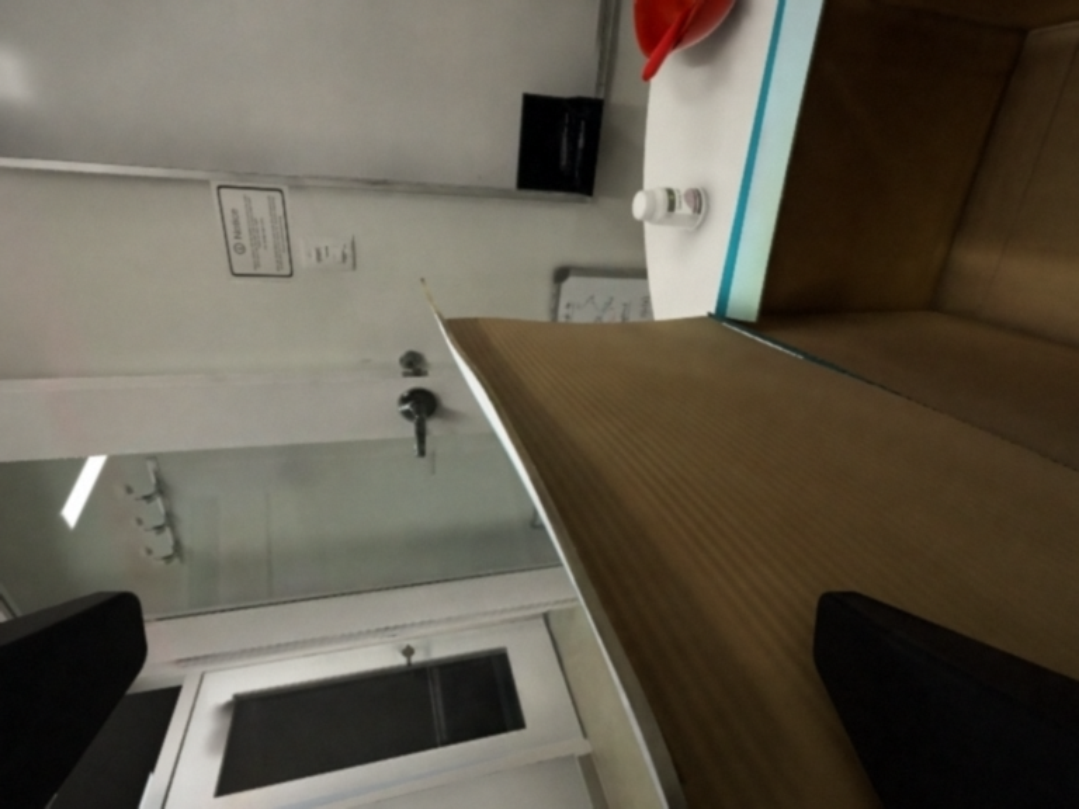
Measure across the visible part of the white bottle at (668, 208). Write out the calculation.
True size ~ 7.8 cm
Edges: (632, 208), (707, 208)
Apparent size = 707 - 632 = 75 px
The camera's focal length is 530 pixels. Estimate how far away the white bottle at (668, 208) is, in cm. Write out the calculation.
Depth = focal length * true size / apparent size = 530 * 7.8 / 75 = 55.1 cm
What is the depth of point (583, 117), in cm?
125.9
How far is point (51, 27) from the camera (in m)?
0.965
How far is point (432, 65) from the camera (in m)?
1.147
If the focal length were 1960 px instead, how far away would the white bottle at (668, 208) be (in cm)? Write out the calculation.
Depth = focal length * true size / apparent size = 1960 * 7.8 / 75 = 203.8 cm
